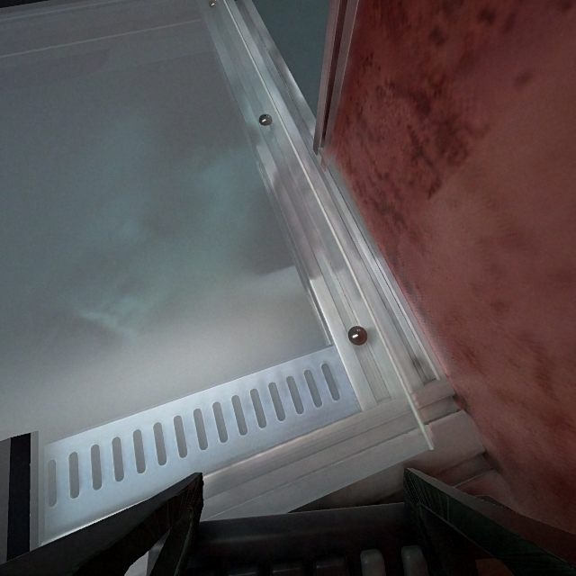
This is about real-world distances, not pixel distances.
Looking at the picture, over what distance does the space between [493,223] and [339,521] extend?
13.7 cm

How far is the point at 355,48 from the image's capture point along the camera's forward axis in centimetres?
12.1

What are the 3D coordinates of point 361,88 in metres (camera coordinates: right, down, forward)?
(0.041, -0.111, 0.132)

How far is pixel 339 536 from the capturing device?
100mm

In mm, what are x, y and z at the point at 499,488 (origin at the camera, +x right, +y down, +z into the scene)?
(107, 102, 120)

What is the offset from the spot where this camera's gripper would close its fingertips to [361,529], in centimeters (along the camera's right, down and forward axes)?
(2.4, 1.1, -0.9)

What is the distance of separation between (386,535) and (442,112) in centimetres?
17.5

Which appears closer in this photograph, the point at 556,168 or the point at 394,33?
the point at 556,168

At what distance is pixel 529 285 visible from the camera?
3.15 inches

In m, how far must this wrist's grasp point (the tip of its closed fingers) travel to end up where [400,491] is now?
0.05

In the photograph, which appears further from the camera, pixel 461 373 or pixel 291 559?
pixel 461 373

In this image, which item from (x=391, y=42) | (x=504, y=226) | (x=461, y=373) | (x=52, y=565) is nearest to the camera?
(x=52, y=565)

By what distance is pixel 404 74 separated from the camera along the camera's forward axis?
102 mm

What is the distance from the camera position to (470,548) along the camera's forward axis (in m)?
0.09

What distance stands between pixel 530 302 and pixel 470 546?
3.91 inches

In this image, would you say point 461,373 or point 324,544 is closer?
point 324,544

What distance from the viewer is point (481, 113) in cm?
7.8

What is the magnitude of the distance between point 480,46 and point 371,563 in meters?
0.19

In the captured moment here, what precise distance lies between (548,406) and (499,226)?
0.07 metres

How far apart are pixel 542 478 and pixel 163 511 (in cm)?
14.7

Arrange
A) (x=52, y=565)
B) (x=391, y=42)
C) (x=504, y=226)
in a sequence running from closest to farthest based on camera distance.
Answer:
(x=52, y=565), (x=504, y=226), (x=391, y=42)

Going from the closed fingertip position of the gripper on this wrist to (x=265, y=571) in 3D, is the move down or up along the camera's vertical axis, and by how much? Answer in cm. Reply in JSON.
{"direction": "down", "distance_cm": 2.2}

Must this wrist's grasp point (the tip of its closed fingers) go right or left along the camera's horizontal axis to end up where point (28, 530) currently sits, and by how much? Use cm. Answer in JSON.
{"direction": "left", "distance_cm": 12.8}

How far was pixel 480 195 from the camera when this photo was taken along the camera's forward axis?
87 mm

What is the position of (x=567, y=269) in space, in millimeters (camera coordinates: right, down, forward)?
(82, -5, 69)

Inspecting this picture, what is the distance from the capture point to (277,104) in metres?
0.21

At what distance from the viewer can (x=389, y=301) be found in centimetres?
16.1
